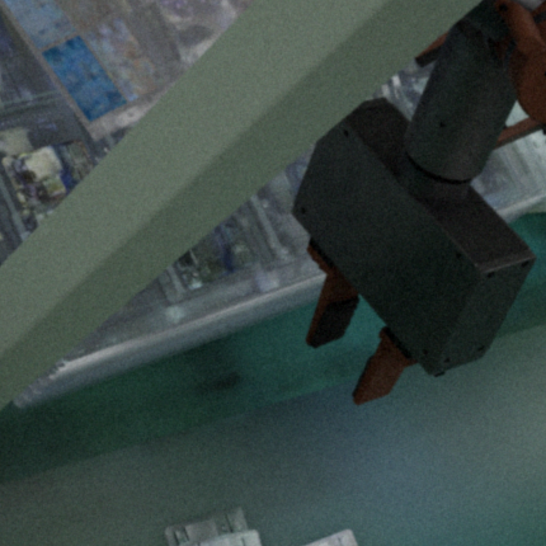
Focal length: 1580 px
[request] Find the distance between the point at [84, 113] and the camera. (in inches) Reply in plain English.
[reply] Around 39.8 in.
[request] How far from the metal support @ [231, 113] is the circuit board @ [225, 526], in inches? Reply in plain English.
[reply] Estimated: 22.0 in.
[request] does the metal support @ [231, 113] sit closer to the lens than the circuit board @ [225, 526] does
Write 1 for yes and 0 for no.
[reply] 1
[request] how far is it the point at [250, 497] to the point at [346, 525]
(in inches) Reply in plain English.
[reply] Roughly 3.0 in.
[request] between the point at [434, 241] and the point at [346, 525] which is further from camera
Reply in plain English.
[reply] Farther: the point at [346, 525]
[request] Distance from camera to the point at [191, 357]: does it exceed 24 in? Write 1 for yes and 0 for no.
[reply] 1
